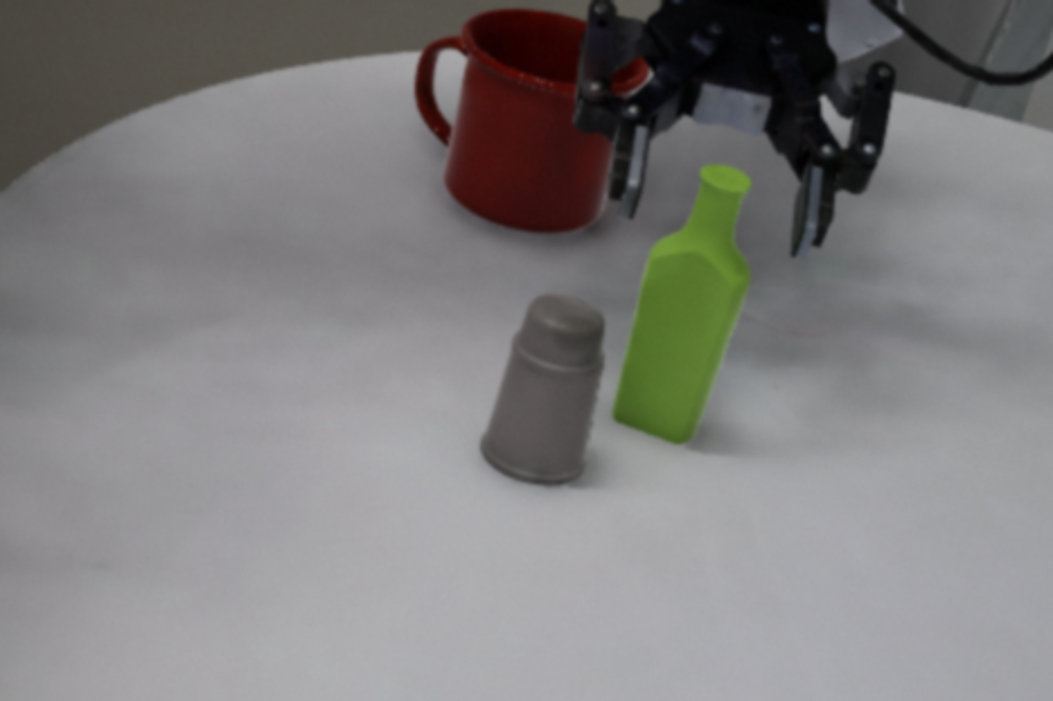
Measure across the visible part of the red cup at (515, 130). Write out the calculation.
Real size ≈ 11.2 cm
Edge pixels: (490, 11), (537, 234)
Size in the image = √((537 - 490)² + (234 - 11)²) = 228 px
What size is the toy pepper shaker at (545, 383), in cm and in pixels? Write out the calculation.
Real size ≈ 7.8 cm
Edge pixels: (527, 483), (562, 293)
Size in the image = √((562 - 527)² + (483 - 293)²) = 193 px
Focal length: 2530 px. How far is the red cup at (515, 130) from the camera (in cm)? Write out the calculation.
Distance from the camera = focal length × real size / size in the image = 2530 × 11.2 / 228 = 124.3 cm
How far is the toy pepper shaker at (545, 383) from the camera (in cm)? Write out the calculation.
Distance from the camera = focal length × real size / size in the image = 2530 × 7.8 / 193 = 102.2 cm
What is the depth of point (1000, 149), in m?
1.45
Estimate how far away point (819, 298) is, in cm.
122.6
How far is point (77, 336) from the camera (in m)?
1.03
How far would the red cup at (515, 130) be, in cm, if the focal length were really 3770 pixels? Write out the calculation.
Distance from the camera = focal length × real size / size in the image = 3770 × 11.2 / 228 = 185.2 cm
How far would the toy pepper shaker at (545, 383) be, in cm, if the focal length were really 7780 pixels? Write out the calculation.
Distance from the camera = focal length × real size / size in the image = 7780 × 7.8 / 193 = 314.4 cm
